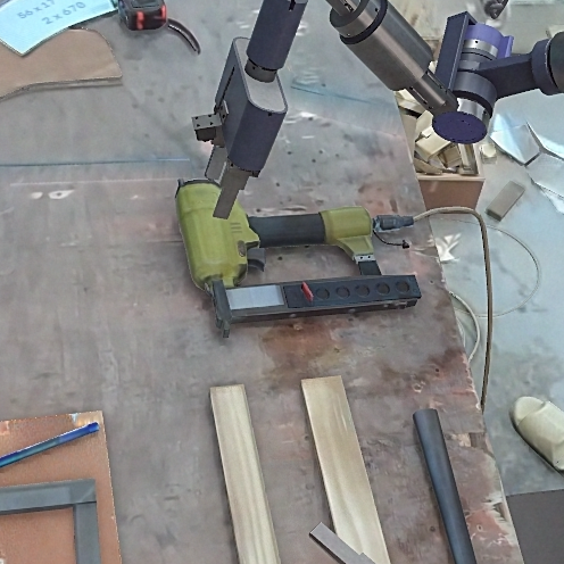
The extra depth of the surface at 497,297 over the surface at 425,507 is 1.21 m.
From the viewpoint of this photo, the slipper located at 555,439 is 2.26 m away.
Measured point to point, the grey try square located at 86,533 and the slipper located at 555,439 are 1.26 m apart.
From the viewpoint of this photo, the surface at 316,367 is 1.46 m away.
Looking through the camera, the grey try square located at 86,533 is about 1.27 m away.
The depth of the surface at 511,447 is 2.31 m.
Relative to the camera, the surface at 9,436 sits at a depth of 1.35 m.
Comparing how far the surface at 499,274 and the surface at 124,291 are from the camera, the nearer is the surface at 124,291.
